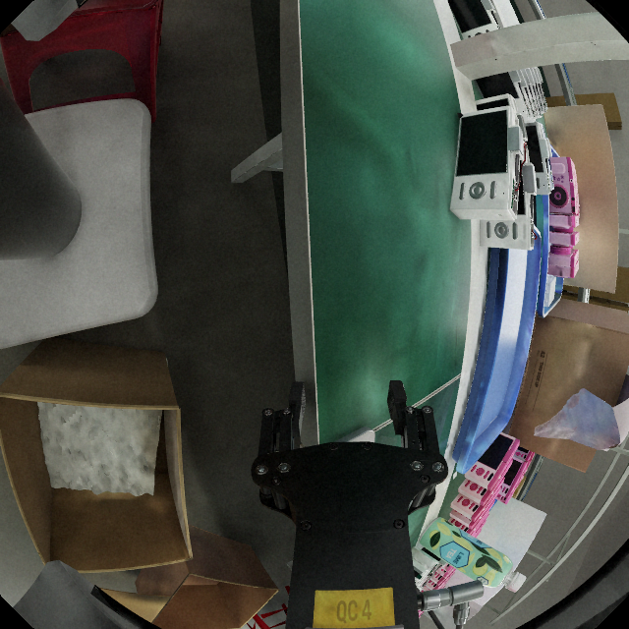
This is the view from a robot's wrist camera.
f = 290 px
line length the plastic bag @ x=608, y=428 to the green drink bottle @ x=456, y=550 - 30.7 cm.
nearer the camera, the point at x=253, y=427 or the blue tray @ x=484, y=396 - The blue tray @ x=484, y=396.
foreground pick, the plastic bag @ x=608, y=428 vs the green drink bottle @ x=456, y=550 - The plastic bag.
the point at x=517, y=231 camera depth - 23.5 cm.
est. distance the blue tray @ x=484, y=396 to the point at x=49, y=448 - 97.8 cm.
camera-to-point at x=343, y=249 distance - 17.1 cm.
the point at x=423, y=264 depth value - 22.0 cm.
